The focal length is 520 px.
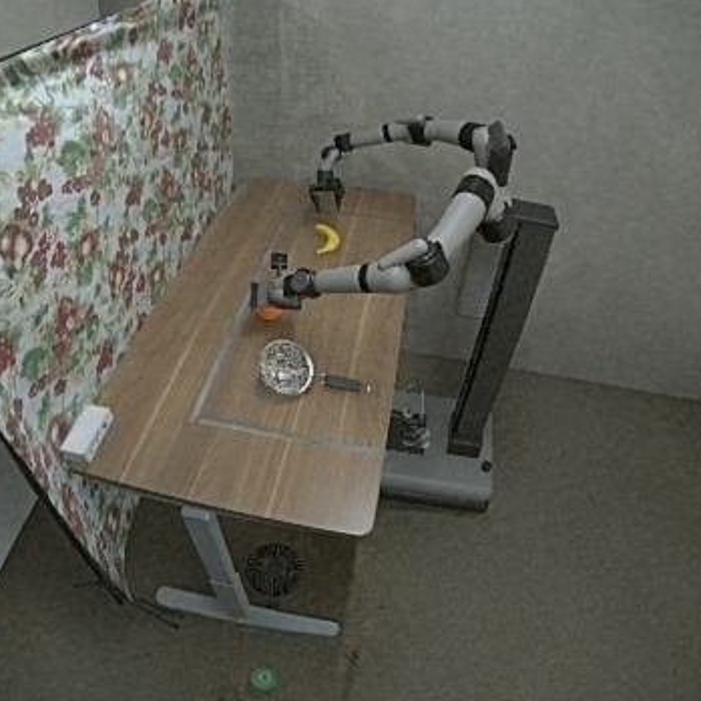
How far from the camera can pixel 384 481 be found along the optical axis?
190.1 cm

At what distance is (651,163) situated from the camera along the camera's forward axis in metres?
1.757

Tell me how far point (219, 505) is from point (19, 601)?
4.237 feet

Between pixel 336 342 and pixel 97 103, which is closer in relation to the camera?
pixel 97 103

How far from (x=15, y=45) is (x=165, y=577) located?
6.515ft

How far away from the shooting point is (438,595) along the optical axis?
1753 millimetres

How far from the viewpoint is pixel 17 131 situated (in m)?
0.719

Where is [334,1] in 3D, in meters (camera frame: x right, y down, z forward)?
(-0.045, -1.254, 1.576)

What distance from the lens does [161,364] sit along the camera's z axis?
4.331 ft

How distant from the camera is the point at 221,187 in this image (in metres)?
1.955

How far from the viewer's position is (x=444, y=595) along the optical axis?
1754mm

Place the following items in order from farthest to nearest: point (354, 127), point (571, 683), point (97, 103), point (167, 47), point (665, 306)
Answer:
point (665, 306) → point (354, 127) → point (571, 683) → point (167, 47) → point (97, 103)

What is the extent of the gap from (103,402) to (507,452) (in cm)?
171.2

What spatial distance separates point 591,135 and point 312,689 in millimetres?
2242

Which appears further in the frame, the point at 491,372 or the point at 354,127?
the point at 354,127

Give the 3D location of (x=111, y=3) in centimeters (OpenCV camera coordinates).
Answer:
(-94.9, -142.0, 162.5)

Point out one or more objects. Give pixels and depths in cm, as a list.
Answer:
- black slotted disc (276, 569): 171.0 cm
- white power outlet box (87, 422): 110.8 cm

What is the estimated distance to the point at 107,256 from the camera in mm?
1146
